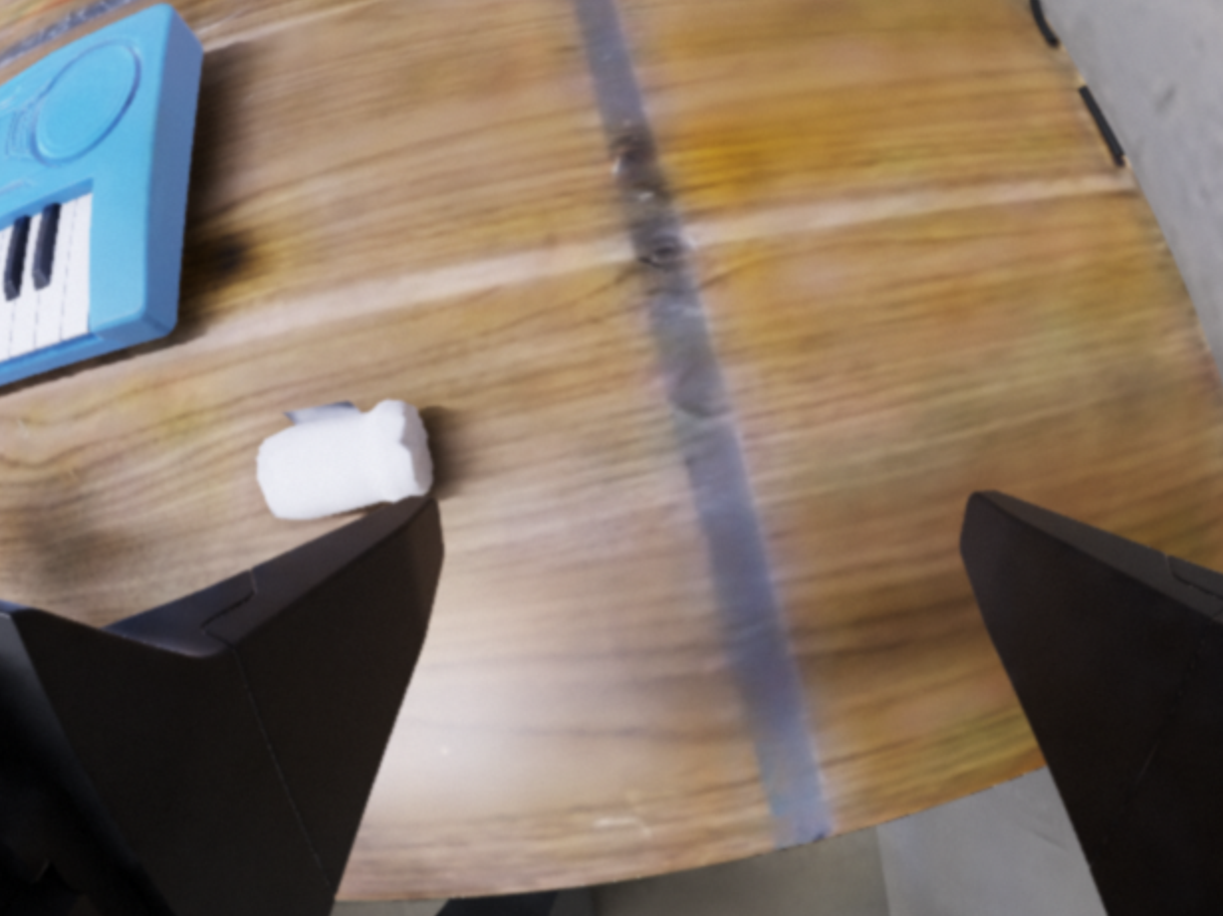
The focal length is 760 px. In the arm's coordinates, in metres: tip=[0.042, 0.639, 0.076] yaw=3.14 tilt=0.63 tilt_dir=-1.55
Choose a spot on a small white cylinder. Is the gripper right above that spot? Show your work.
Small white cylinder: at (357, 455)
Going straight down, the gripper lands at: (682, 584)
Offset right in the image ≈ -0.102 m
Offset up in the image ≈ 0.037 m
Image right, in the arm's axes = (cos(yaw), sin(yaw)) = (cos(3.14), sin(3.14)) = (-1.000, 0.002)
Image up, in the arm's axes = (-sin(yaw), cos(yaw)) = (-0.002, -1.000)
Move = offset right × image right + offset up × image up = -0.102 × (-1.000, 0.002) + 0.037 × (-0.002, -1.000) = (0.102, -0.037) m
Goal = tip + move = (0.042, 0.639) + (0.102, -0.037) = (0.144, 0.602) m
Length of the move = √(0.102² + (-0.037)²) = 0.109 m
Lined up (within 0.02 m)? 0.109 ≥ 0.02, so no
